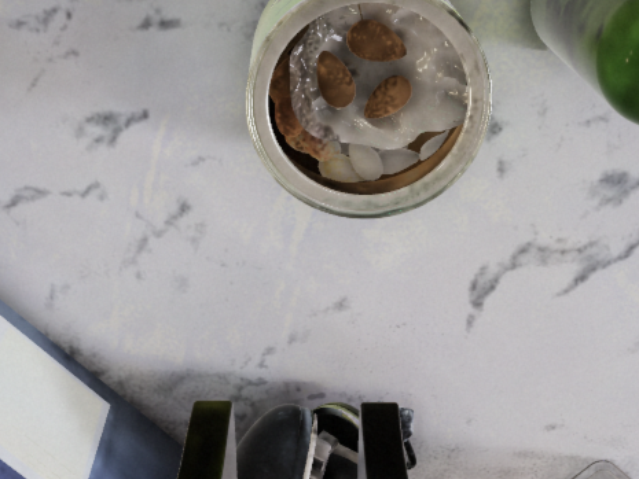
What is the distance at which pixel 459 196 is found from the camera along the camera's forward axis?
16.18 inches

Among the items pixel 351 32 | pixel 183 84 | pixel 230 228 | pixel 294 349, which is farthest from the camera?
pixel 294 349

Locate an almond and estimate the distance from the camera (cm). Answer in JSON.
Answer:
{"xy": [370, 41], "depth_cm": 33.3}

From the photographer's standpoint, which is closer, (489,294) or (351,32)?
(351,32)

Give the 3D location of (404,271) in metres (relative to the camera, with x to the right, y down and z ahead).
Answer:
(0.039, 0.014, 0.426)

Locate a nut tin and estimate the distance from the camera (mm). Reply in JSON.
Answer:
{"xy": [281, 80], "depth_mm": 343}

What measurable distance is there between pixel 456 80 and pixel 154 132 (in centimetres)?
13.1

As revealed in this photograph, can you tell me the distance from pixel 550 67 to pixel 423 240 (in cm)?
9.3

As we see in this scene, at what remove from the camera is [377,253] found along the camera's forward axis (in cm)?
42.2

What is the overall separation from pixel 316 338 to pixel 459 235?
0.083 meters

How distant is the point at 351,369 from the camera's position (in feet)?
1.470

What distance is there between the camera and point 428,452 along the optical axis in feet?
1.544

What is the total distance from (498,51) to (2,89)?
20.5cm

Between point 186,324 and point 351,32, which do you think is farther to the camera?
point 186,324

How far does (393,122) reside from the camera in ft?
1.150

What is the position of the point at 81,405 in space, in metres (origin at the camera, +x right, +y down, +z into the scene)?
(-0.106, 0.074, 0.418)

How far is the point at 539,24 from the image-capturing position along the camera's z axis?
361 mm

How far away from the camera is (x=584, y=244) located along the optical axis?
0.423 meters

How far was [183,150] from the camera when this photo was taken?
0.398m
